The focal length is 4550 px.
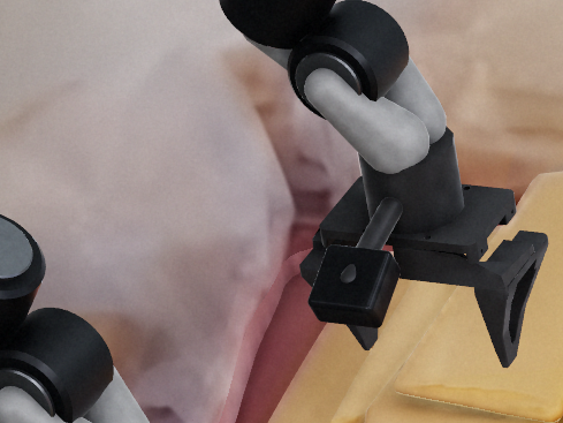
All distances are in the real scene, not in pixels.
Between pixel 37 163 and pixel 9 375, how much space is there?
34.59 inches

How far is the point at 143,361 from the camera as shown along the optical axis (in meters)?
3.088

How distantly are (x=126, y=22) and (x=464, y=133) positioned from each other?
10.57 inches

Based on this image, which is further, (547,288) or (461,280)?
(547,288)

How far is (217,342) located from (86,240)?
119mm

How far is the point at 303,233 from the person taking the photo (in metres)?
3.289

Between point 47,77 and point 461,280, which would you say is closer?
point 461,280

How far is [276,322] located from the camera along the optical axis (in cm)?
325.5

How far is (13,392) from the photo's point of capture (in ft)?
7.661

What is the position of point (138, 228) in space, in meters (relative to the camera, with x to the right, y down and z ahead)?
(-0.099, 0.012, 3.156)

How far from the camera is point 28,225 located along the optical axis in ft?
10.337

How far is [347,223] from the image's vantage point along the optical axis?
2.681m

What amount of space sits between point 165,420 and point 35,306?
12.7 cm

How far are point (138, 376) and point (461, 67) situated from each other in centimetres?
38.6

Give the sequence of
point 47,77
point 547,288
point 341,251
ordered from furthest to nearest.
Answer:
point 47,77, point 547,288, point 341,251

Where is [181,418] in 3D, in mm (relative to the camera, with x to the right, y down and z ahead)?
(-67, 139, 3061)

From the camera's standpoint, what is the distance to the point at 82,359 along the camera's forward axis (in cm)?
234.9

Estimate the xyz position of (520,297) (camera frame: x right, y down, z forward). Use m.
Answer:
(0.142, 0.051, 2.697)

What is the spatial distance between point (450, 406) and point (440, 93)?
1.272ft

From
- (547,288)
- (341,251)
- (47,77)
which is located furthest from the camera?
(47,77)

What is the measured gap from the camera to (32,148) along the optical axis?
10.580 ft

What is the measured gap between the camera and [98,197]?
10.391 ft

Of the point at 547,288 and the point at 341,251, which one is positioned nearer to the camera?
the point at 341,251
